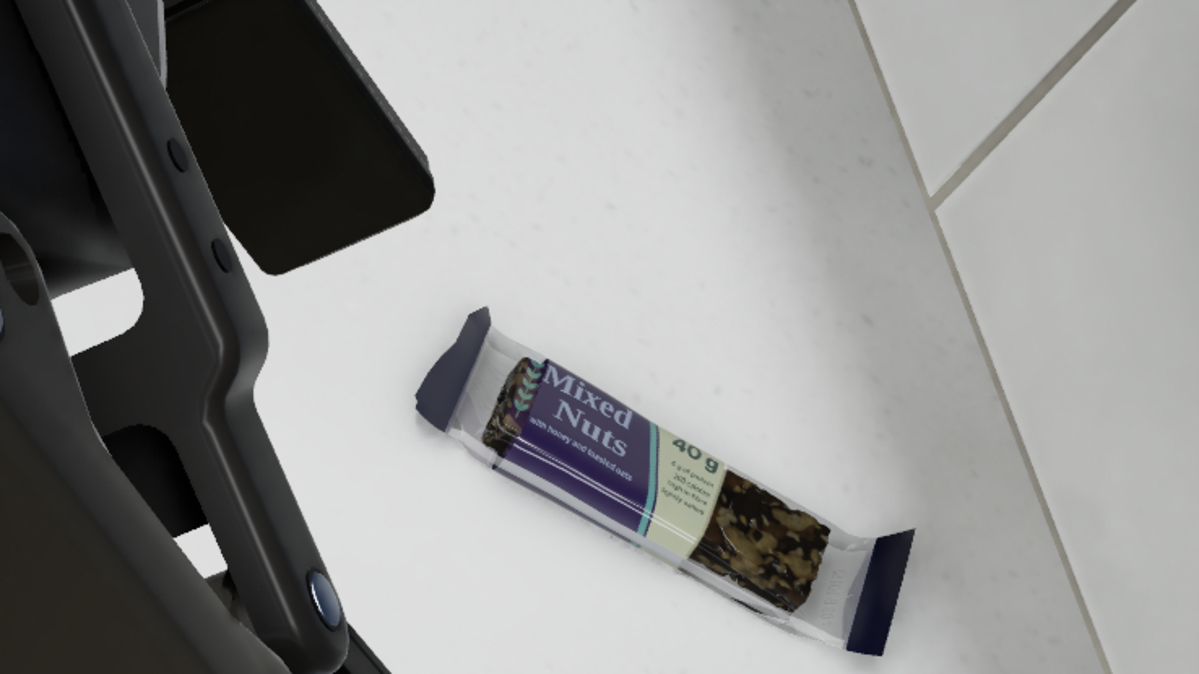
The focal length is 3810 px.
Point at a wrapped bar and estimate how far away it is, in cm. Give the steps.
Pixel: (494, 419)
Edges: (433, 364), (896, 604)
Apparent span = sqrt((896 - 433)^2 + (604 - 364)^2) = 522 px
Physical span ≈ 15.7 cm
Distance = focal length * physical span / apparent span = 3810 * 15.7 / 522 = 114.6 cm
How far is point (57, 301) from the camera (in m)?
1.081
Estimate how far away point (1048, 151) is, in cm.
119.1
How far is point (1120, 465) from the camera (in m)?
1.171
